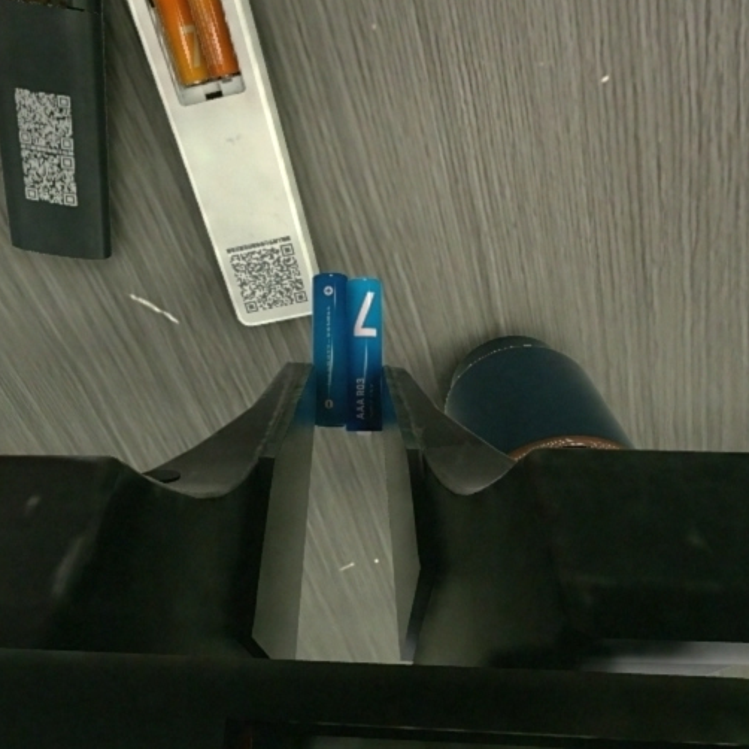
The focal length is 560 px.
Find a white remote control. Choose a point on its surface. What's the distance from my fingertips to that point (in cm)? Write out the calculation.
Where the fingertips would meet: at (346, 355), depth: about 14.6 cm
White remote control: at (251, 164), depth: about 20.1 cm
Forward = object depth - fingertip depth = 20.1 - 14.6 = 5.5 cm
Right of the fingertips: about -3.4 cm
Down from the fingertips: about -6.5 cm
Straight-line distance = sqrt(forward^2 + right^2 + down^2) = sqrt(5.5^2 + (-3.4)^2 + (-6.5)^2) = 9.2 cm
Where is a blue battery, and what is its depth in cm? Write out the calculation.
Location: (334, 363)
Edges: (329, 273), (329, 426)
Span in the image = 426 - 273 = 153 px
Actual span: about 4.2 cm
Distance from the camera = focal length * actual span / span in the image = 560 * 4.2 / 153 = 15.4 cm
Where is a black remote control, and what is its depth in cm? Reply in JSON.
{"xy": [54, 103], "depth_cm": 19.9}
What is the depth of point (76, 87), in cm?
19.8
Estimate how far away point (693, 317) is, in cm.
24.8
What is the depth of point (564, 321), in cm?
25.1
